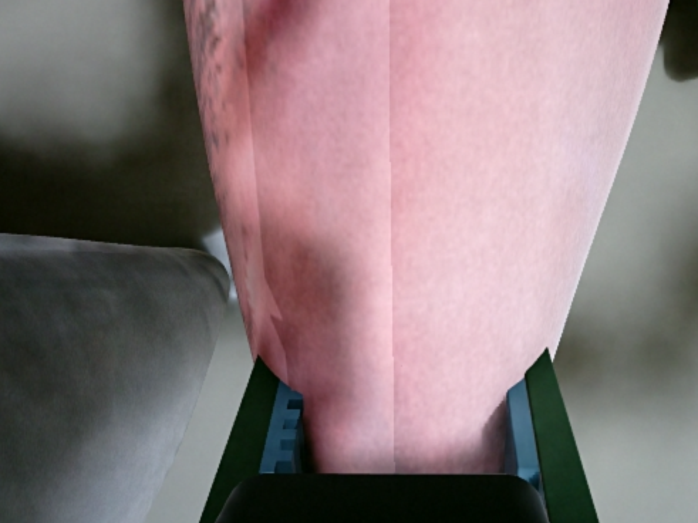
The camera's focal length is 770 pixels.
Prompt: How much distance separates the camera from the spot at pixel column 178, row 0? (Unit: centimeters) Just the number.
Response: 44.4

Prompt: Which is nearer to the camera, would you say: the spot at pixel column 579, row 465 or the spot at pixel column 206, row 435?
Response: spot at pixel column 579, row 465

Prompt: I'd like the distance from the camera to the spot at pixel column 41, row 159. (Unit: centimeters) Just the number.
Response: 44.3

